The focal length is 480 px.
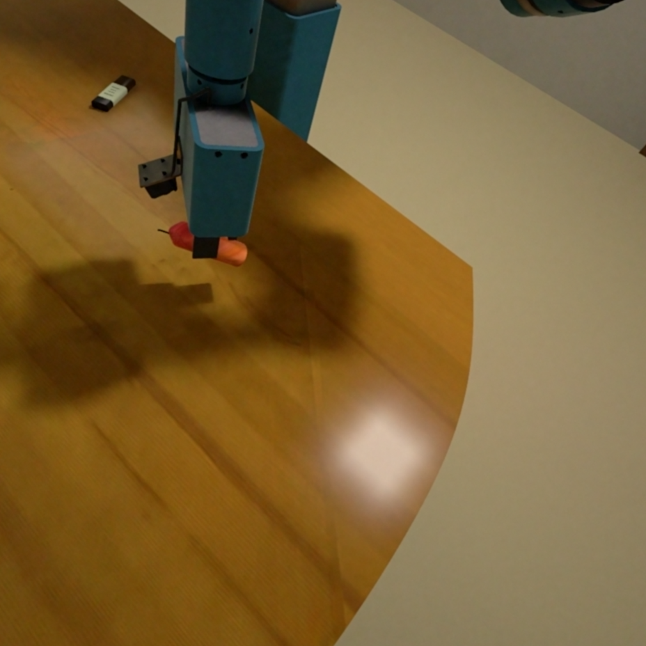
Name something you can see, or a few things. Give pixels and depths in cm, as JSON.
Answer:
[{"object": "lighter", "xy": [123, 83], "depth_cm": 69.4}]

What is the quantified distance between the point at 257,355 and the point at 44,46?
24.16 inches

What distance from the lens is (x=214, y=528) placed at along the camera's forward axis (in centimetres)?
39.8

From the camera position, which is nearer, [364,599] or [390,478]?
[364,599]

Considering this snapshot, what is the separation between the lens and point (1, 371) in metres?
0.427

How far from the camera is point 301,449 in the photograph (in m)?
0.456

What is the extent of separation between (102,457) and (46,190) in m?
0.337

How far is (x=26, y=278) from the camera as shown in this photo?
48.6 centimetres

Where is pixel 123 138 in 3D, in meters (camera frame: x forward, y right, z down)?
(0.643, -0.269, -0.250)

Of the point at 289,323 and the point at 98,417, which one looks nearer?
the point at 98,417

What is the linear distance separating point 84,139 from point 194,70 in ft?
1.233

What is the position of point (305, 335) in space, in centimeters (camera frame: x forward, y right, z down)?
(53.1, -1.9, 1.4)

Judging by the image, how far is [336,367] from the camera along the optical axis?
0.517 m

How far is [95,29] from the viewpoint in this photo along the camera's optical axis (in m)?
0.779

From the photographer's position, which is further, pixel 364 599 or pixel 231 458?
pixel 231 458

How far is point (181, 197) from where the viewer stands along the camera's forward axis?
0.606 m

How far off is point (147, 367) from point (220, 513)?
153 millimetres

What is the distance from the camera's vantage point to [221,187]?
1.107ft
